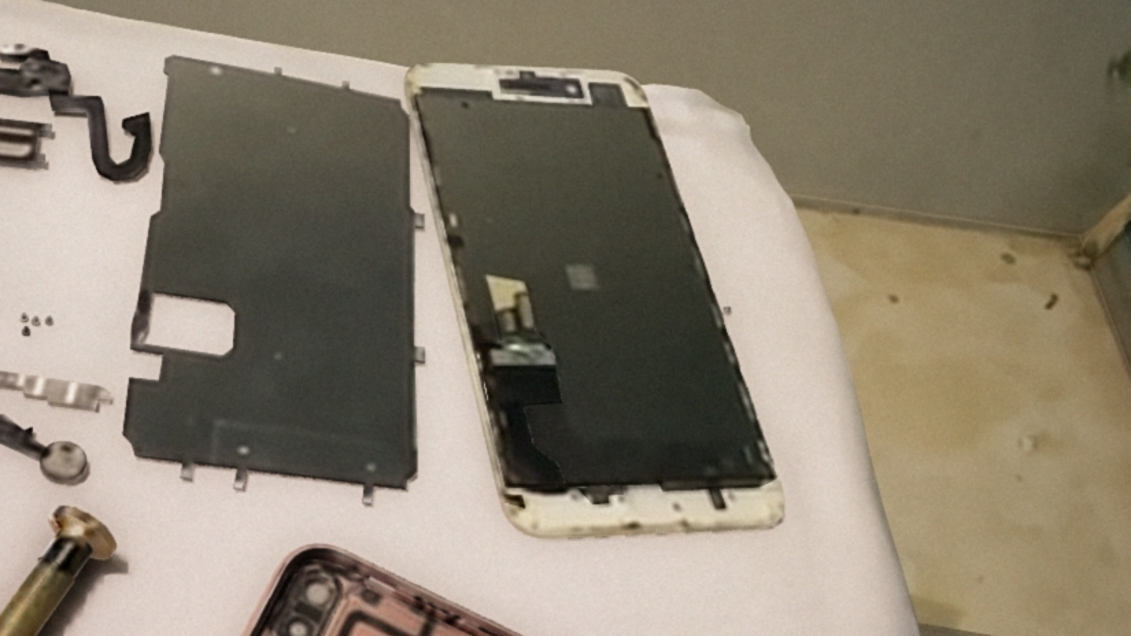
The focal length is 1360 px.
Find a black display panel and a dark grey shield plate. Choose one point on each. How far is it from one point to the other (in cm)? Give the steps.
Black display panel: pixel (597, 420), depth ≈ 34.5 cm
Dark grey shield plate: pixel (268, 152), depth ≈ 36.5 cm
Difference in the image plane ≈ 11.2 cm
Depth difference = 36.5 - 34.5 = 2.0 cm
Straight-line distance = √(difference in the image plane² + depth difference²) = √(11.2² + 2.0²) = 11.4 cm
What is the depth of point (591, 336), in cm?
35.9
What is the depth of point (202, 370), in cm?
32.5
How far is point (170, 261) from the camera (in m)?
0.34
